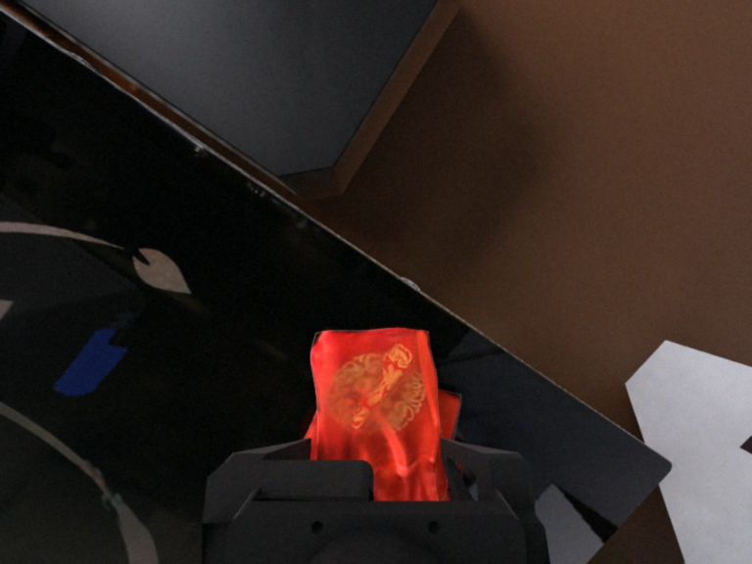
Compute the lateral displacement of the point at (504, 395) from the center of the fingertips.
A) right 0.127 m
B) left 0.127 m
A
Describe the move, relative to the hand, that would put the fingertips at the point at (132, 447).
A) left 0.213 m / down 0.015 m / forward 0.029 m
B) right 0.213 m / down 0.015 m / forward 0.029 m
A
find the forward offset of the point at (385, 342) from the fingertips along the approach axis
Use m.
0.011 m
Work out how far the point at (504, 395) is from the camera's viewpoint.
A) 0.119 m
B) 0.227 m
B
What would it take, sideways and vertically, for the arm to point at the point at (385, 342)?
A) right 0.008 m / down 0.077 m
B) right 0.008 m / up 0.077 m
B
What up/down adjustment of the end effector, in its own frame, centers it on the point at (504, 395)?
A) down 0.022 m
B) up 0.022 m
B
